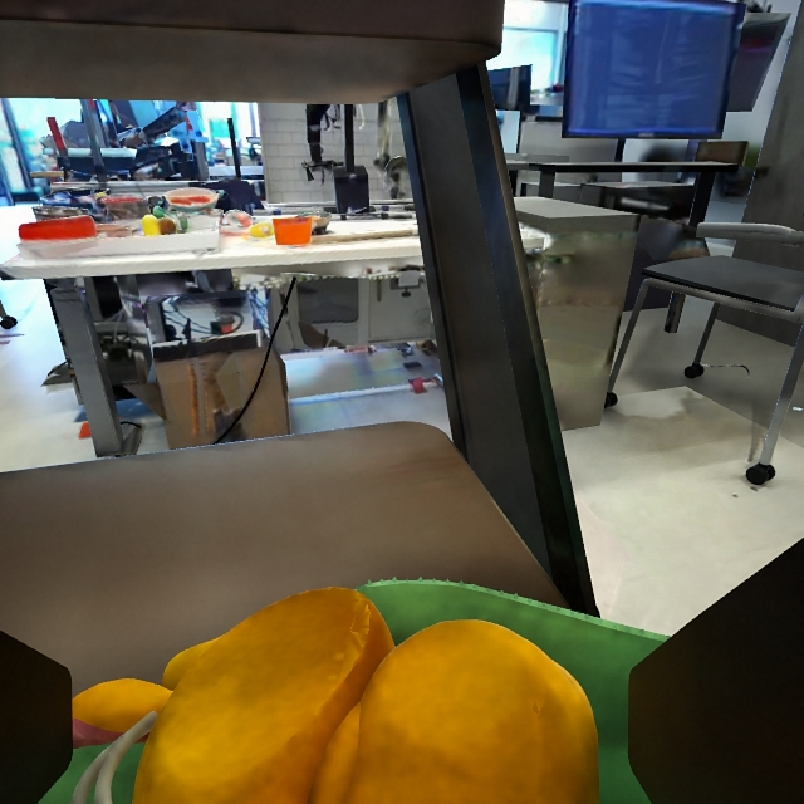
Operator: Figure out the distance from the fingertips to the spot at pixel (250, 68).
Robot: 15 centimetres.
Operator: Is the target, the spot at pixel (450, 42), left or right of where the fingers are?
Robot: Right.
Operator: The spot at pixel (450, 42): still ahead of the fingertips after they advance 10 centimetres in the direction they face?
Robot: Nope.
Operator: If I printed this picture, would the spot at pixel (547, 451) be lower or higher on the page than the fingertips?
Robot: Higher.
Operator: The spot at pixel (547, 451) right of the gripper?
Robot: Yep.
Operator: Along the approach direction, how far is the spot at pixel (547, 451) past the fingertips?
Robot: 6 centimetres.
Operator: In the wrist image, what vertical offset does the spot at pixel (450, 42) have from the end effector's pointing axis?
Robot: Up: 11 centimetres.
